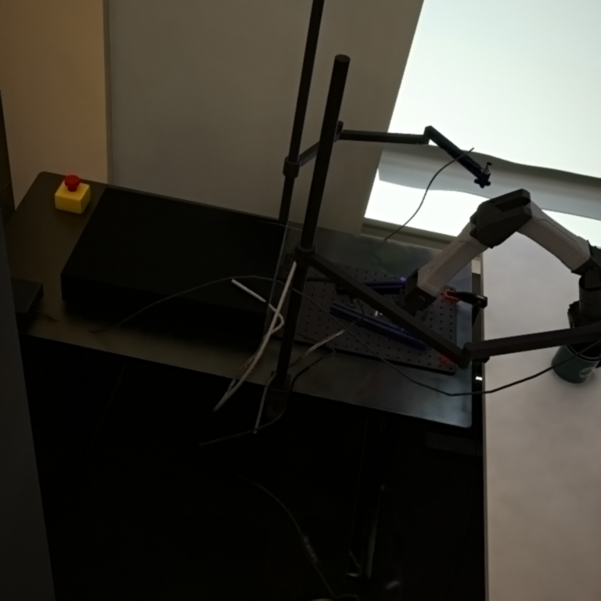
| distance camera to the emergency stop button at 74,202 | 2.2 metres |
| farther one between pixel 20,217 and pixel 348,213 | Pixel 348,213 |
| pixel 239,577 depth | 2.4 metres |
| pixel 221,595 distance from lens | 2.4 metres |
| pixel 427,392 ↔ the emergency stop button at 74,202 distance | 1.0 metres |
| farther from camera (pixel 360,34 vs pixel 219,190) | Pixel 219,190 |
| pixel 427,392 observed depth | 1.9 metres |
